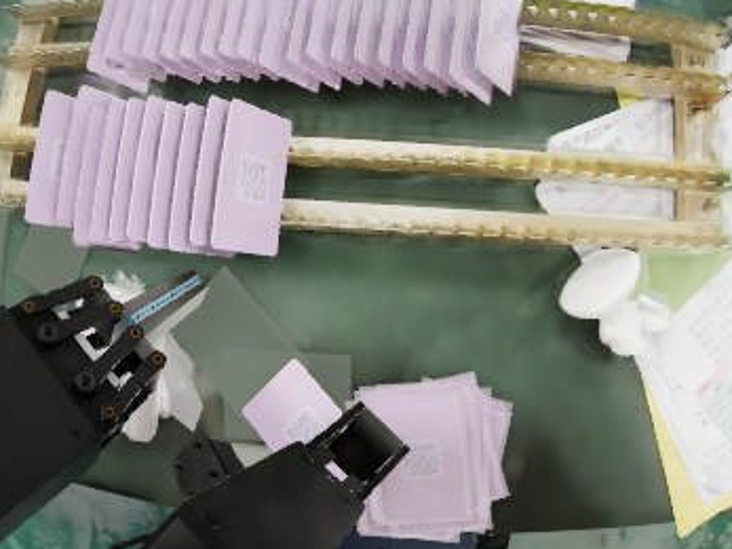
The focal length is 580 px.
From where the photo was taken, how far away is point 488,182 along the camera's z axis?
38.5cm

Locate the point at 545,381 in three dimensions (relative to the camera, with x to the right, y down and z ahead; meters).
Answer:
(0.118, 0.074, 0.376)

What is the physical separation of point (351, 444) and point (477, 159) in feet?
0.644

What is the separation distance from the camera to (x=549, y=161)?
360 millimetres

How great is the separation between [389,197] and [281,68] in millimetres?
114

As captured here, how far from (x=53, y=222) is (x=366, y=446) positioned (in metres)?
0.247

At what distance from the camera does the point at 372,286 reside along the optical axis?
0.392m

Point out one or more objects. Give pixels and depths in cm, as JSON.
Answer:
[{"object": "clear sleeve", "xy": [237, 343], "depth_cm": 39.4}, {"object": "wooden slotted rack", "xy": [707, 186], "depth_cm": 33.2}]

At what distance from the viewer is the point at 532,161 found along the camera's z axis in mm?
362

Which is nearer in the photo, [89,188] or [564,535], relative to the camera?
[89,188]

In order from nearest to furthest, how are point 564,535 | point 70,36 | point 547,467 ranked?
1. point 547,467
2. point 70,36
3. point 564,535

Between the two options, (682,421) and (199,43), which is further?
(682,421)

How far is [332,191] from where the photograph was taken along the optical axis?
397mm

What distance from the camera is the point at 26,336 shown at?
0.290 m

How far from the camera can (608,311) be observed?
32.2 centimetres

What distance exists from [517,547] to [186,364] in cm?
96.1

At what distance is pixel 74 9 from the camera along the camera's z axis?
39.6 cm

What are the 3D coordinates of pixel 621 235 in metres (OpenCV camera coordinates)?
(0.166, -0.024, 0.354)
